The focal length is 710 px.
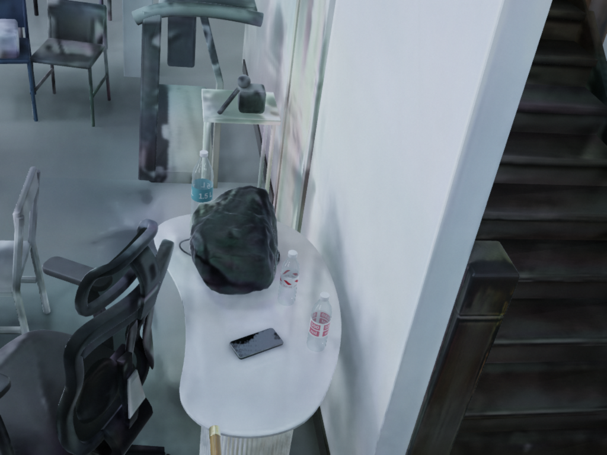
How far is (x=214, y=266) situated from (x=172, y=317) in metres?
1.250

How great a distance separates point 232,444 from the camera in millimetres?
2085

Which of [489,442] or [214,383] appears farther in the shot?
[489,442]

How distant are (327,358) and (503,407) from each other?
0.946m

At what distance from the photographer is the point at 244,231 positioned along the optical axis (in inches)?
93.55

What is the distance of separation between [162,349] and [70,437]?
3.603 ft

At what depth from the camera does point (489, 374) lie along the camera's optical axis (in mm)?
2940

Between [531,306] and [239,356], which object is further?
[531,306]

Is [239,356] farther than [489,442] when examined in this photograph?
No

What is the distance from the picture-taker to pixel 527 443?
2.846m

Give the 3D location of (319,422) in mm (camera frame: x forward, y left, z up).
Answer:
(2882, -66, -788)

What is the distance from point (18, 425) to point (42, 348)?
347mm

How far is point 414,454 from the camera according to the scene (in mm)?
2201

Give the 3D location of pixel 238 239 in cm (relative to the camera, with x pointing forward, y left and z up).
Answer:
(234.2, 21.3, -4.0)

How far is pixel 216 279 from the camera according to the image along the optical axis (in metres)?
2.285

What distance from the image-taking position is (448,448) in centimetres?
220.9

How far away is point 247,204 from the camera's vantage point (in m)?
2.495
